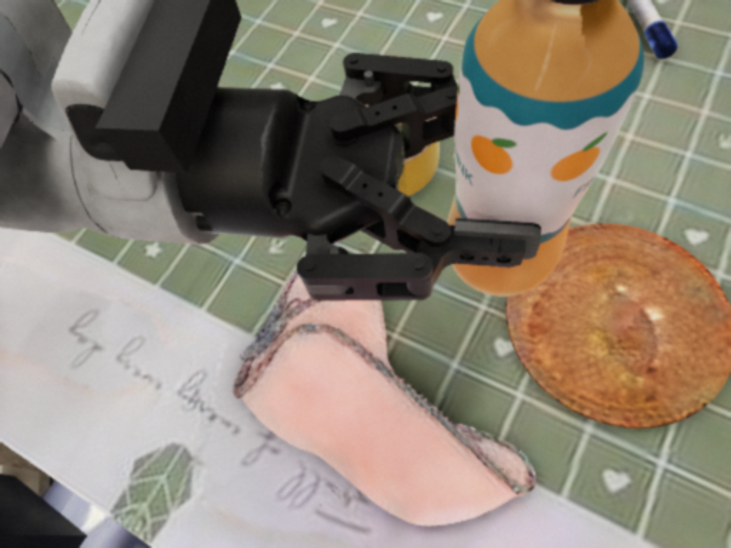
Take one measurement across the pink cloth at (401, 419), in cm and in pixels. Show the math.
True size ≈ 20.6 cm
Opposite edges: (264, 324), (515, 497)
Apparent size = √((515 − 264)² + (497 − 324)²) = 305 px
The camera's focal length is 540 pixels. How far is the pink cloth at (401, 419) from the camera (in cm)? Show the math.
Distance = focal length × true size / apparent size = 540 × 20.6 / 305 = 36.5 cm
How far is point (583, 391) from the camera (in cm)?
36.2
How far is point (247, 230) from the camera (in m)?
0.268
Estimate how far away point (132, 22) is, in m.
0.215
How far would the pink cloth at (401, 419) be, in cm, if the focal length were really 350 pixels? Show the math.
Distance = focal length × true size / apparent size = 350 × 20.6 / 305 = 23.6 cm
